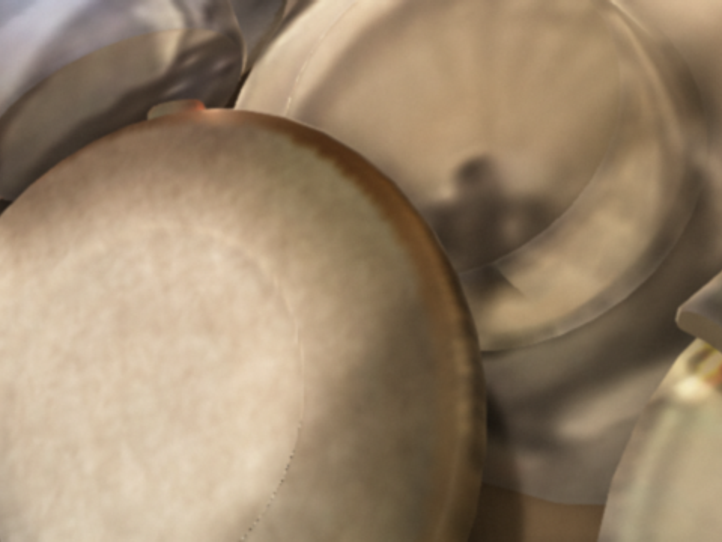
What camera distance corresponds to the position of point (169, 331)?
165mm

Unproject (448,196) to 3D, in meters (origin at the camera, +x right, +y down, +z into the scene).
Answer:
(0.014, -0.012, 0.163)

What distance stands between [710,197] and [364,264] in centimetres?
5.6

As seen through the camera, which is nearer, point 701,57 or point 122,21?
point 701,57

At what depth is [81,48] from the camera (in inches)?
7.79

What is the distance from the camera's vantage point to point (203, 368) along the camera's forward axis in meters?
0.158

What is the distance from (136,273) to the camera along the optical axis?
175 millimetres

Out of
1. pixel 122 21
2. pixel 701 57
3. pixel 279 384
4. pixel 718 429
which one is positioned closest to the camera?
pixel 718 429

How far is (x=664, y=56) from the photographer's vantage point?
0.561 feet

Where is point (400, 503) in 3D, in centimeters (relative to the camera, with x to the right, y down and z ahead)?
(0.5, 2.9, 12.9)

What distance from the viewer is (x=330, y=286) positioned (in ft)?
0.496

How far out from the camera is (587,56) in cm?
16.1

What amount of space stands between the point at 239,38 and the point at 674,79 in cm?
9.7

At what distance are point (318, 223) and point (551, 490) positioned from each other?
0.175 ft

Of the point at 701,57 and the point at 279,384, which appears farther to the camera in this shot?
the point at 701,57

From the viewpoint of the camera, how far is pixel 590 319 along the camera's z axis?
6.45 inches

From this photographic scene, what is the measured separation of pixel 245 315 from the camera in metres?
0.159

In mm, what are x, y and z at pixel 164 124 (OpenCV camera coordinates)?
(-36, -27, 187)

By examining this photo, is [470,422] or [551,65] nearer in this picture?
[470,422]

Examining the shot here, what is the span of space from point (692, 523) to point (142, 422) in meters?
0.083

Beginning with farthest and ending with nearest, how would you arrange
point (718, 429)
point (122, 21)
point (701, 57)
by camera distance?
1. point (122, 21)
2. point (701, 57)
3. point (718, 429)

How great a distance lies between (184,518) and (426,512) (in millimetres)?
38

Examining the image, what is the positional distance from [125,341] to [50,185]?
4.3cm
